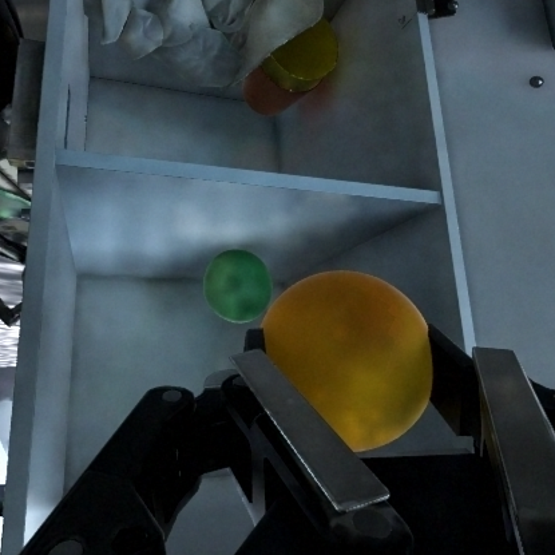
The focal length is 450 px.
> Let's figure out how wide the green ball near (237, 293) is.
6.0 centimeters
